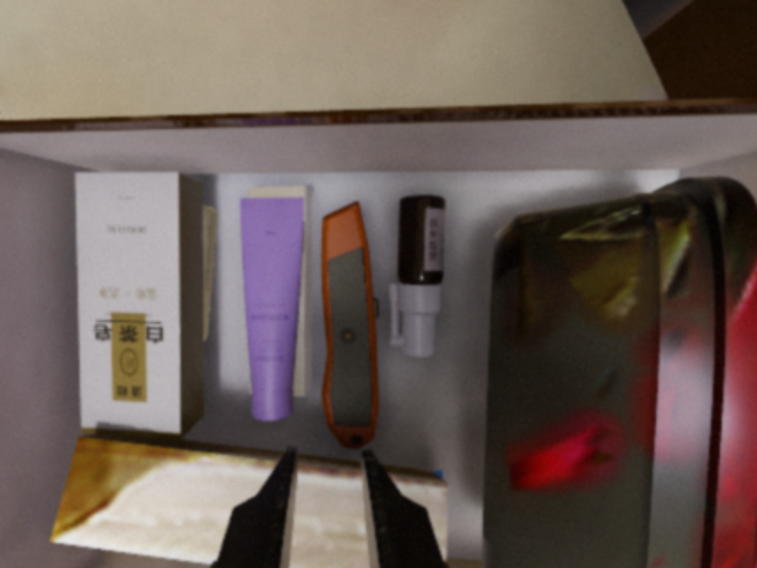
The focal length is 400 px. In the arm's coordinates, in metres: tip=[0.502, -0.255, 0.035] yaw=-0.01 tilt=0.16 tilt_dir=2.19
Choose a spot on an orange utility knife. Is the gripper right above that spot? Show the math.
Orange utility knife: pixel (351, 376)
Spot straight below the gripper: (344, 372)
Error right in the picture ≈ 0.004 m
Error up in the picture ≈ -0.002 m
Picture right, in the arm's axes = (cos(yaw), sin(yaw)) = (cos(-0.01), sin(-0.01)) = (1.000, -0.010)
Picture up, in the arm's axes = (-sin(yaw), cos(yaw)) = (0.010, 1.000)
Move = error right × picture right + error up × picture up = 0.004 × (1.000, -0.010) + (-0.002) × (0.010, 1.000) = (0.004, -0.002) m
Goal = tip + move = (0.502, -0.255) + (0.004, -0.002) = (0.506, -0.257) m
Length of the move = √(0.004² + (-0.002)²) = 0.004 m
Lined up (within 0.02 m)? 0.004 < 0.02, so yes
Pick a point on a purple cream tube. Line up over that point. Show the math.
Purple cream tube: pixel (271, 312)
Spot straight below the gripper: (344, 372)
Error right in the picture ≈ -0.037 m
Error up in the picture ≈ 0.039 m
Picture right, in the arm's axes = (cos(yaw), sin(yaw)) = (cos(-0.01), sin(-0.01)) = (1.000, -0.010)
Picture up, in the arm's axes = (-sin(yaw), cos(yaw)) = (0.010, 1.000)
Move = error right × picture right + error up × picture up = -0.037 × (1.000, -0.010) + 0.039 × (0.010, 1.000) = (-0.037, 0.039) m
Goal = tip + move = (0.502, -0.255) + (-0.037, 0.039) = (0.465, -0.216) m
Length of the move = √((-0.037)² + 0.039²) = 0.054 m
Already lined up (within 0.02 m)? 0.054 ≥ 0.02, so no
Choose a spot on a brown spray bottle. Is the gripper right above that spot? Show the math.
Brown spray bottle: pixel (420, 218)
Spot straight below the gripper: (344, 372)
Error right in the picture ≈ 0.041 m
Error up in the picture ≈ 0.088 m
Picture right, in the arm's axes = (cos(yaw), sin(yaw)) = (cos(-0.01), sin(-0.01)) = (1.000, -0.010)
Picture up, in the arm's axes = (-sin(yaw), cos(yaw)) = (0.010, 1.000)
Move = error right × picture right + error up × picture up = 0.041 × (1.000, -0.010) + 0.088 × (0.010, 1.000) = (0.042, 0.088) m
Goal = tip + move = (0.502, -0.255) + (0.042, 0.088) = (0.544, -0.167) m
Length of the move = √(0.042² + 0.088²) = 0.098 m
Lined up (within 0.02 m)? 0.098 ≥ 0.02, so no
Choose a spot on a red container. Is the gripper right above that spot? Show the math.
Red container: pixel (619, 354)
Spot straight below the gripper: (344, 372)
Error right in the picture ≈ 0.103 m
Error up in the picture ≈ 0.034 m
Picture right, in the arm's axes = (cos(yaw), sin(yaw)) = (cos(-0.01), sin(-0.01)) = (1.000, -0.010)
Picture up, in the arm's axes = (-sin(yaw), cos(yaw)) = (0.010, 1.000)
Move = error right × picture right + error up × picture up = 0.103 × (1.000, -0.010) + 0.034 × (0.010, 1.000) = (0.103, 0.033) m
Goal = tip + move = (0.502, -0.255) + (0.103, 0.033) = (0.605, -0.222) m
Length of the move = √(0.103² + 0.033²) = 0.108 m
Lined up (within 0.02 m)? 0.108 ≥ 0.02, so no
